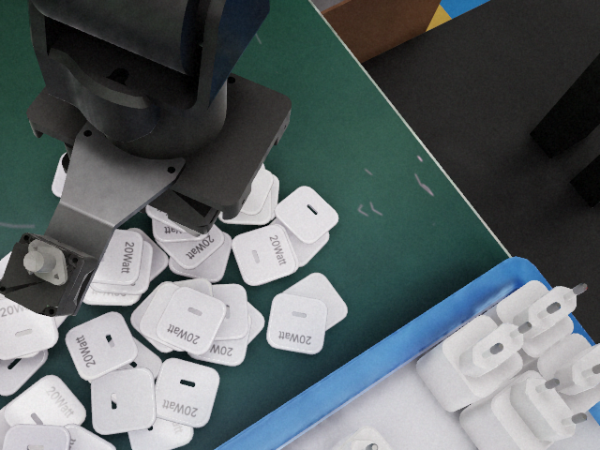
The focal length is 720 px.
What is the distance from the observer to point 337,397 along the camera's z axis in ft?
1.170

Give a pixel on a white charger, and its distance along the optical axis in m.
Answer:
(469,377), 0.347 m

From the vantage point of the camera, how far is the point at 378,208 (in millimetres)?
437

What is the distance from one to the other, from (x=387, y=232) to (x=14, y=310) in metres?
0.212

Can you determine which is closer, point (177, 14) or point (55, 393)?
point (177, 14)

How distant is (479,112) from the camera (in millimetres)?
1099

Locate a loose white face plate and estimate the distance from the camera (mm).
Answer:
(280,260), 408 mm

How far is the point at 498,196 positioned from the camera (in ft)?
3.425

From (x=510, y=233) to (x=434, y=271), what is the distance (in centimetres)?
63.5

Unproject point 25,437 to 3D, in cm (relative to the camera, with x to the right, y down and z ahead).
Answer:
(-13.3, 10.3, 34.8)

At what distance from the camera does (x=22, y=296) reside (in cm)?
26.8

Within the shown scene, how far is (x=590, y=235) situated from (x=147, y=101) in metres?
0.914

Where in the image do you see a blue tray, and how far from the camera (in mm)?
(442, 320), 381 mm

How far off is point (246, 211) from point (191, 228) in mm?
87

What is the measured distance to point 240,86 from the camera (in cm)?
33.1

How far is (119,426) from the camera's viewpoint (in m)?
0.358

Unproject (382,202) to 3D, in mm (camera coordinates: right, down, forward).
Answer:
(51, -13, 439)

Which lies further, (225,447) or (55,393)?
(55,393)

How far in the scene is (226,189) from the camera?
30.5 centimetres

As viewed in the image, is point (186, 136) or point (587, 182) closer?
point (186, 136)
